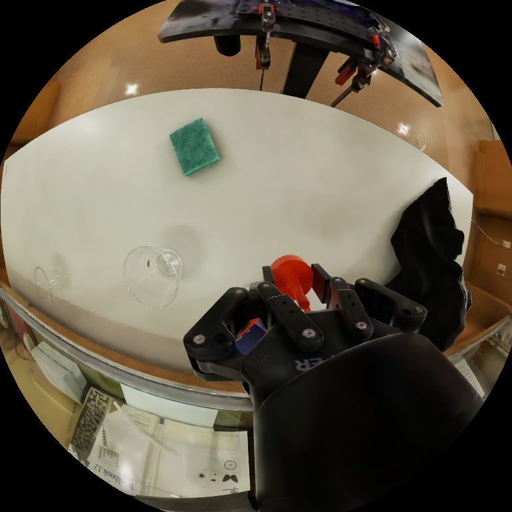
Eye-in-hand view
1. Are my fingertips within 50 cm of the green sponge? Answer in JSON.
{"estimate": true}
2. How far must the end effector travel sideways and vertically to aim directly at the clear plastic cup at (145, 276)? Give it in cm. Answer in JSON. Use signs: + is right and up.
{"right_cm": -21.5, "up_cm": -4.9}
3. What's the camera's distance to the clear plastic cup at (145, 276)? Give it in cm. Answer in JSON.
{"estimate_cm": 27.5}
